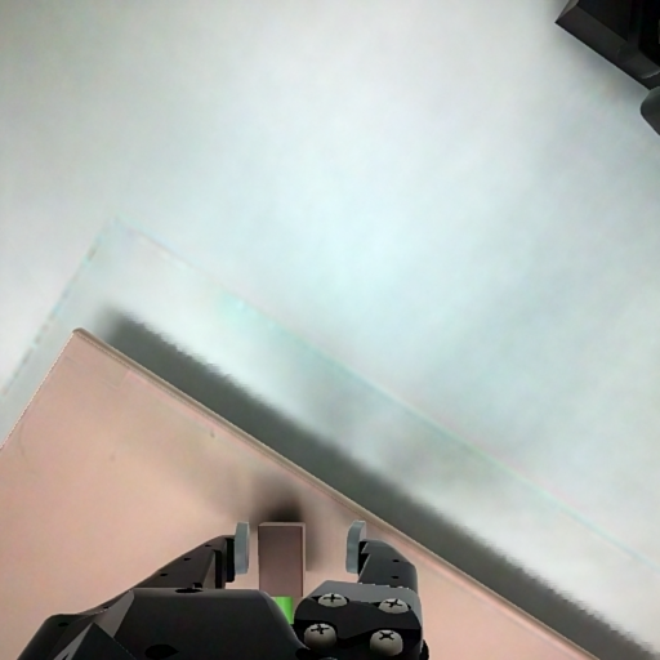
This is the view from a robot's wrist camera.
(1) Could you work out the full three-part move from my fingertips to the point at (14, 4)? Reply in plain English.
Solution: In the tool frame, the point at (14, 4) is offset from the fingertips by 7.8 cm to the left, 14.3 cm up and 2.3 cm forward.
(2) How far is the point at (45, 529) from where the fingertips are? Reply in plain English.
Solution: The distance separating the point at (45, 529) from the fingertips is 7.1 cm.
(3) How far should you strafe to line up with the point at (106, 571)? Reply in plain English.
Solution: The sideways correction needed to align the end effector with the point at (106, 571) is 5.5 cm to the left.
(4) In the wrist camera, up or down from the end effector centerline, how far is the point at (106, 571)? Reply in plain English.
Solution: The gripper's vertical error to the point at (106, 571), expressed in its own frame, is 1.1 cm down.
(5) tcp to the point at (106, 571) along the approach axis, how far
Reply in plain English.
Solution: The approach depth from the fingertips to the point at (106, 571) is about 0.8 cm.
